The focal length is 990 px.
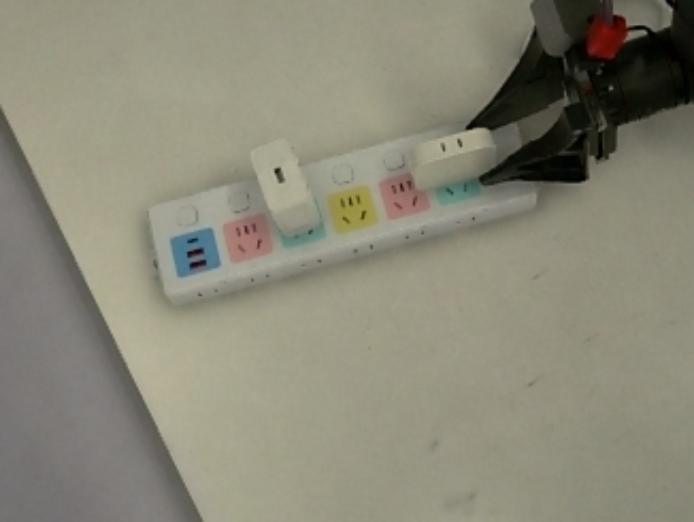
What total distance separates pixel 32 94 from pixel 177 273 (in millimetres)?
226

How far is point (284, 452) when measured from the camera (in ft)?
2.502

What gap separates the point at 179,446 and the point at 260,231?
0.176 meters

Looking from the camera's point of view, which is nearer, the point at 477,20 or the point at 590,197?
the point at 590,197

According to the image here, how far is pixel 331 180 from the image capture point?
0.793m

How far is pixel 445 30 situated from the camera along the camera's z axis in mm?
855

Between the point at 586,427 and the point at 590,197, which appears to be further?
the point at 590,197

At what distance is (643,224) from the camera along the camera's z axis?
78.1 centimetres

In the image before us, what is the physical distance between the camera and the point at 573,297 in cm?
77.0

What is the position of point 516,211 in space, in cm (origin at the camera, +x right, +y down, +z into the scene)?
(13.7, -4.0, 79.2)

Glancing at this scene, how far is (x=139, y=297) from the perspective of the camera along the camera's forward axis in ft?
2.676

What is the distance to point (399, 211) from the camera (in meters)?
0.777

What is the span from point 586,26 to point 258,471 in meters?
0.404

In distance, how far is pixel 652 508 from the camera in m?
0.714

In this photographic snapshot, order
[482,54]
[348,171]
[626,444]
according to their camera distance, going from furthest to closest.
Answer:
[482,54] → [348,171] → [626,444]

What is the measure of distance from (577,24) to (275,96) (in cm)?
31.8

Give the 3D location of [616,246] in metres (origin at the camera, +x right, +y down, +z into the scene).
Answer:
(0.216, -0.012, 0.778)
